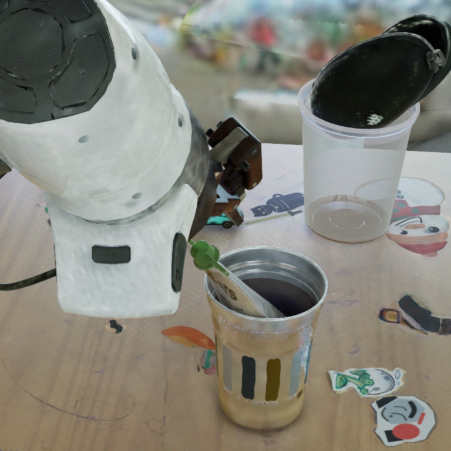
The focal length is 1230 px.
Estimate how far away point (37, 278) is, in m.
0.713
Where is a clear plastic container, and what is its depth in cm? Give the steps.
Pixel: (332, 158)
Edge pixels: (303, 155), (400, 177)
Span in the image = sqrt((400 - 303)^2 + (177 - 155)^2) = 99 px
Real span: about 9.6 cm
Distance from the camera = focal length * real span / span in the image = 1230 * 9.6 / 99 = 119.3 cm
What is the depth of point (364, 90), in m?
1.093
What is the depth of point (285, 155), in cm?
136.9
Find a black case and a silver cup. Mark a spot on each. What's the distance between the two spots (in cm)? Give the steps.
Black case: pixel (391, 88), depth: about 108.1 cm
Silver cup: pixel (266, 358), depth: about 94.3 cm
Difference across the image: about 24.9 cm
Depth difference = 108.1 - 94.3 = 13.8 cm
Straight-line distance = sqrt(difference across the image^2 + depth difference^2) = sqrt(24.9^2 + 13.8^2) = 28.5 cm
